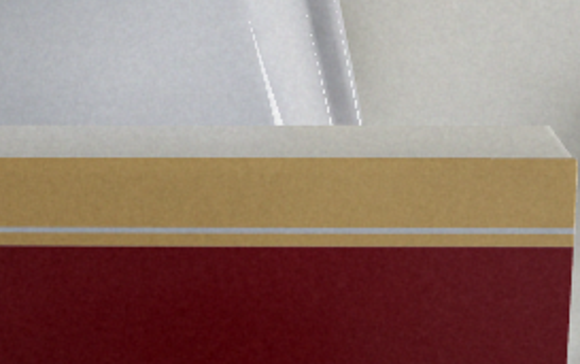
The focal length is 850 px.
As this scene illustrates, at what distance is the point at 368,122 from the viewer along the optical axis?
0.531ft

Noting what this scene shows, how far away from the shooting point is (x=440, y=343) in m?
0.079

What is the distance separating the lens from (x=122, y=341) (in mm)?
77

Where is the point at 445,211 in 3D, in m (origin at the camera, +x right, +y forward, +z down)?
(0.014, 0.079, 0.003)

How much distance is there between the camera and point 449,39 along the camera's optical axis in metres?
0.160

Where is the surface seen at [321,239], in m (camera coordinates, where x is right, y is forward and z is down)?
(0.003, 0.079, 0.005)

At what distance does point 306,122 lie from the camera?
144 mm

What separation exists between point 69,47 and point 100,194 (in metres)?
0.047

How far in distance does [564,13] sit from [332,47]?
0.051m

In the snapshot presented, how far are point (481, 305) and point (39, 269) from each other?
0.134ft

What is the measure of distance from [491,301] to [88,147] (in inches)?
1.58

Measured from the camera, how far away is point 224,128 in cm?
8.2

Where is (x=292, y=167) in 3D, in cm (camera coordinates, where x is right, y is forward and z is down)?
(0.0, 7.9, -0.1)

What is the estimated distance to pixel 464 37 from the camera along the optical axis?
0.528 feet

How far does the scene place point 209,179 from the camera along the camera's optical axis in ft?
0.257

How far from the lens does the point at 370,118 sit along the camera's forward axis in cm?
16.1
